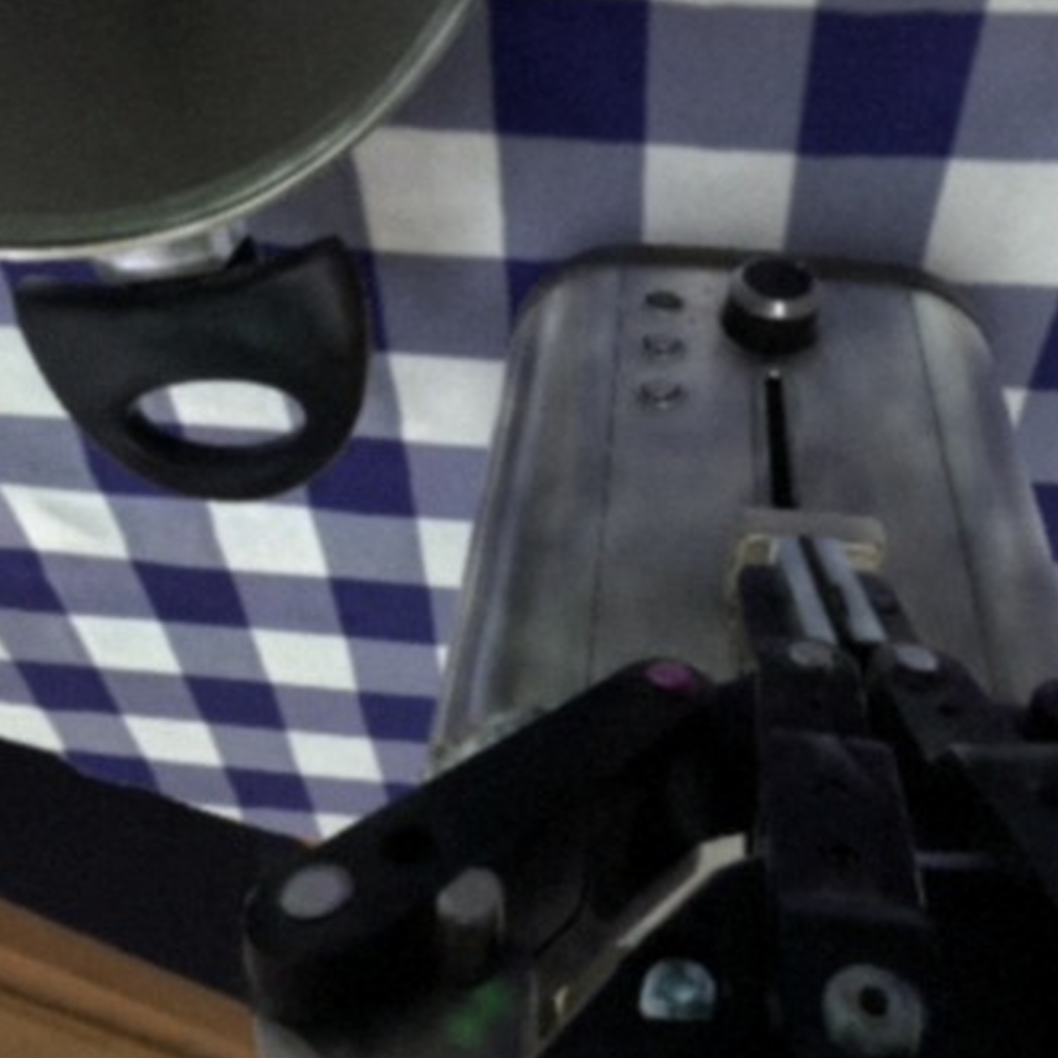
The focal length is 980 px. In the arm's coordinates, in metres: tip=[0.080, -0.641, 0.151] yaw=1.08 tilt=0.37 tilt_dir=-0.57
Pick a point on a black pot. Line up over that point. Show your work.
Black pot: at (270, 312)
Going straight down, the gripper lands at: (756, 180)
Error right in the image ≈ -0.109 m
Error up in the image ≈ 0.012 m (measured in the arm's xy plane; from this camera angle, the point appears below the landing spot)
Image right, in the arm's axes = (cos(yaw), sin(yaw)) = (cos(1.08), sin(1.08)) = (0.471, 0.882)
Image up, in the arm's axes = (-sin(yaw), cos(yaw)) = (-0.882, 0.471)
Move = error right · image right + error up · image up = -0.109 · (0.471, 0.882) + 0.012 · (-0.882, 0.471) = (-0.062, -0.090) m
Target = tip + move = (0.080, -0.641) + (-0.062, -0.090) = (0.018, -0.731) m
Length of the move = √((-0.062)² + (-0.090)²) = 0.109 m
Lined up before moving (within 0.02 m)? 0.109 ≥ 0.02, so no
